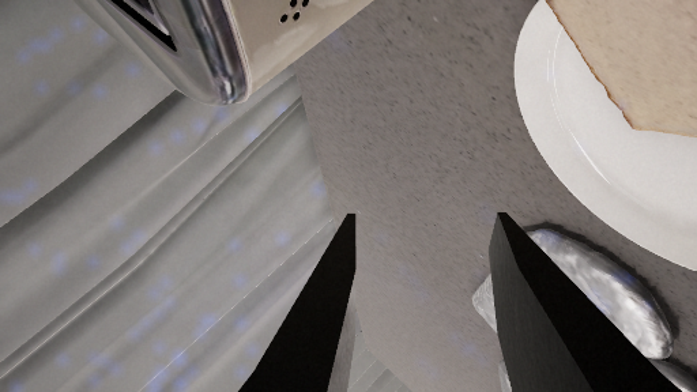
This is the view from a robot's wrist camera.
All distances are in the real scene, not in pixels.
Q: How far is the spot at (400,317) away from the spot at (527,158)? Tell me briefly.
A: I'd say 591 mm.
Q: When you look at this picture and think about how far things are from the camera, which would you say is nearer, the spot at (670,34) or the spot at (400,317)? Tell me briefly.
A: The spot at (670,34) is closest.
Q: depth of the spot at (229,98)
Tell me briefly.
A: Roughly 217 mm from the viewpoint.
